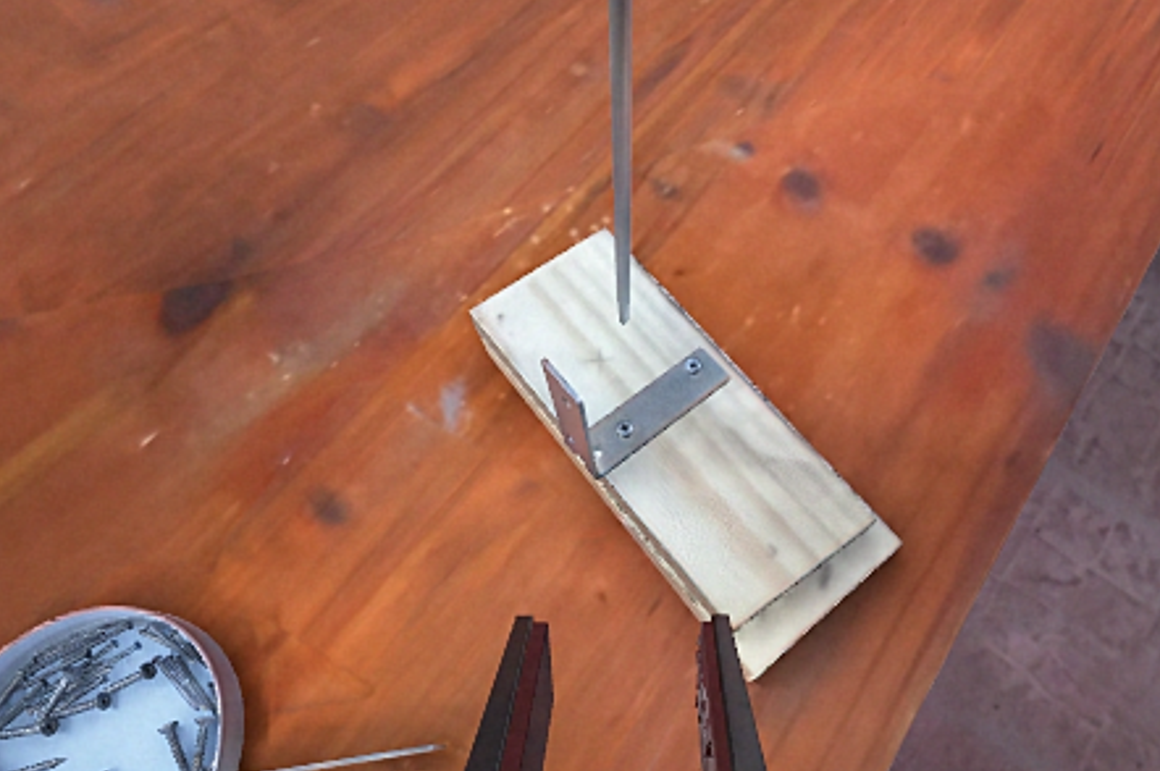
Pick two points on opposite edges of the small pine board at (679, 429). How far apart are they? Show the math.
True span ≈ 15.3 cm
Endpoints: (545, 265), (803, 580)
Apparent span = √((803 − 545)² + (580 − 265)²) = 407 px
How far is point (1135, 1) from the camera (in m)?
0.39
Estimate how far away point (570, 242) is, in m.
0.32
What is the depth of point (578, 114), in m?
0.35
